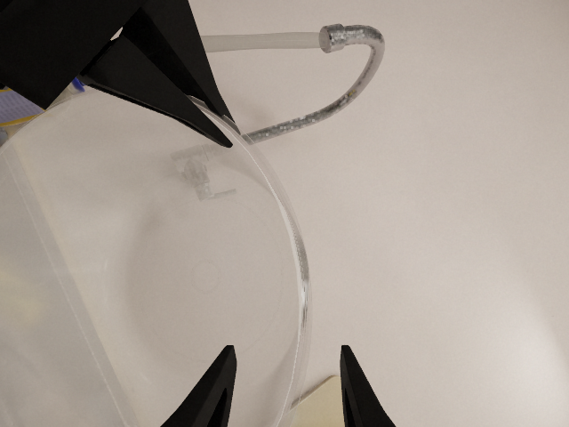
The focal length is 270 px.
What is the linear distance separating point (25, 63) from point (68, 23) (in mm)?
20

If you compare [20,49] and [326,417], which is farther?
[326,417]

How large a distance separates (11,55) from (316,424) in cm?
49.9

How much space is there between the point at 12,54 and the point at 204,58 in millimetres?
67

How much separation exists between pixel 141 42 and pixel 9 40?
5.8cm

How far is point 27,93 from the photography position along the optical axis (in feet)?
0.326

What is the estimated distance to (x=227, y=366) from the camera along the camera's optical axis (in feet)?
0.349

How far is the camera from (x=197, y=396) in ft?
0.289

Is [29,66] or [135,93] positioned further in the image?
[135,93]

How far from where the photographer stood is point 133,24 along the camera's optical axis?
126 mm

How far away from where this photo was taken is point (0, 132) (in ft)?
1.229

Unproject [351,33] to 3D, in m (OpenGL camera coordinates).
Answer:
(0.069, 0.181, -0.261)

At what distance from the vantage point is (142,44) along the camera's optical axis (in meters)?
0.141

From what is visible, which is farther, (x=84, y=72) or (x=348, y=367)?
(x=84, y=72)

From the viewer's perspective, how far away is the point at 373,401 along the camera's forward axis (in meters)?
0.081

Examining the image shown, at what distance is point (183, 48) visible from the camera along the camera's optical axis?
123 millimetres

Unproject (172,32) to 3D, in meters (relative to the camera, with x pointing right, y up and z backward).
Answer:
(-0.046, 0.077, -0.117)

